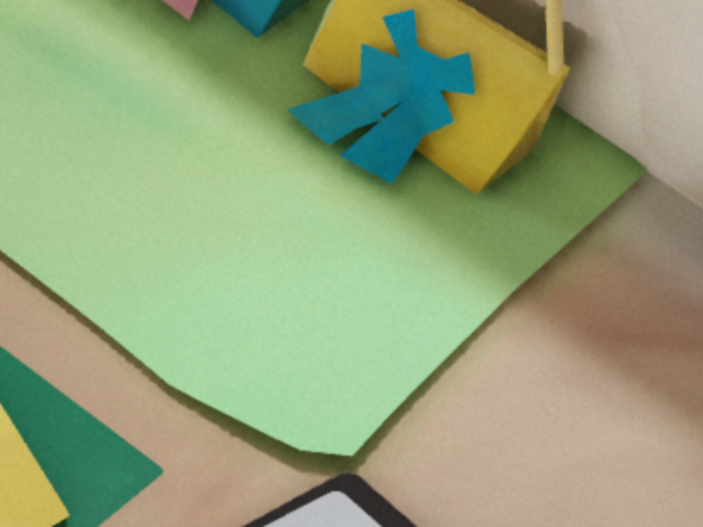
Q: i need the depth for the surface at (55,162)
A rough figure will do.
A: Around 6 ft.
Q: I'd like the distance from the camera to the yellow mini paper handbag seen at (491,75). A rough figure will do.
A: Around 6 ft.
Q: Is the surface at (497,38) less than 10 ft from the camera? Answer yes or no.
A: Yes.
Q: Guess how far the surface at (431,189) is from the lens. A rough figure will do.
A: Around 6 ft.
